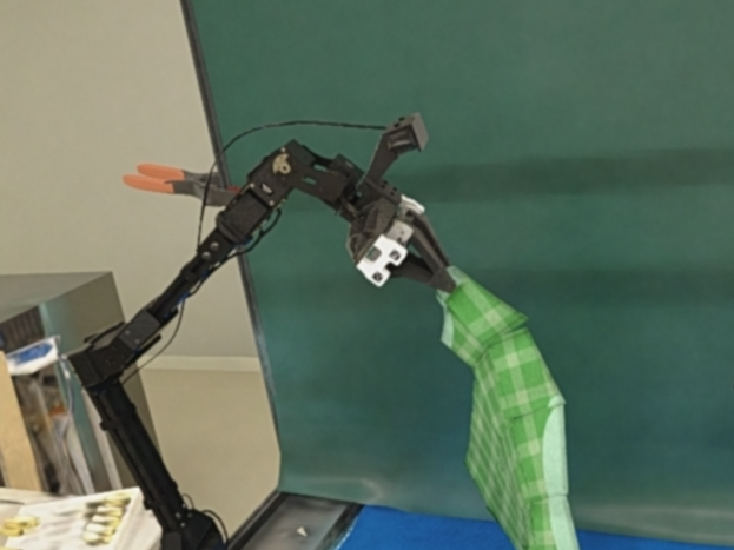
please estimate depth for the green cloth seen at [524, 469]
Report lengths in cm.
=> 83.8 centimeters
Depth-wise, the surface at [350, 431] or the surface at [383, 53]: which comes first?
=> The surface at [383, 53]
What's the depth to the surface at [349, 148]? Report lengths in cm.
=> 122.5 centimeters
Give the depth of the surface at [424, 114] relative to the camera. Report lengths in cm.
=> 115.7 centimeters
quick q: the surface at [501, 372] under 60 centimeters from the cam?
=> No
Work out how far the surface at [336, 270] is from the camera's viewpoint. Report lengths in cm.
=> 130.3 centimeters
